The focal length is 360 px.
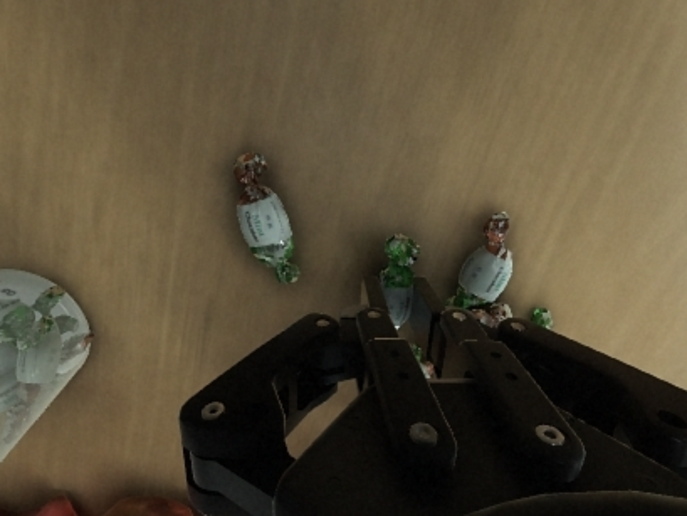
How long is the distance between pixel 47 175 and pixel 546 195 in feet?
0.739

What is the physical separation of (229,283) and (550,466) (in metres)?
0.146

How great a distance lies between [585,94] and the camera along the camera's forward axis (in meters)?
0.157

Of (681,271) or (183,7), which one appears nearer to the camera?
(183,7)

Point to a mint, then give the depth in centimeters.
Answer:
(402, 289), 16.3 centimeters

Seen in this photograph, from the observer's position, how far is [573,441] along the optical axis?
2.87 inches

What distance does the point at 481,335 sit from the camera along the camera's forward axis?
0.118 metres

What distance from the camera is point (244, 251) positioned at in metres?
0.172

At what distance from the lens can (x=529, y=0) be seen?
14.4 centimetres

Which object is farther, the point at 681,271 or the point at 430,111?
the point at 681,271

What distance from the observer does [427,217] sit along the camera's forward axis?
0.561 feet

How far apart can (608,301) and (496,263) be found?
7.5 centimetres

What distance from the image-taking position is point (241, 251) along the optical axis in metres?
0.172

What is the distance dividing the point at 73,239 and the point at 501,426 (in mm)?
189

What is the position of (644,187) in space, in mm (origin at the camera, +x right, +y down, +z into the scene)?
(137, -33, 172)

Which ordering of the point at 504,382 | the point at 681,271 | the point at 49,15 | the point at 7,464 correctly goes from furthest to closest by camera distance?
the point at 7,464 > the point at 681,271 > the point at 49,15 > the point at 504,382

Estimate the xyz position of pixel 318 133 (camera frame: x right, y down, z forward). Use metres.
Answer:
(-0.012, -0.054, 0.156)

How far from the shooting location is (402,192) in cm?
16.6
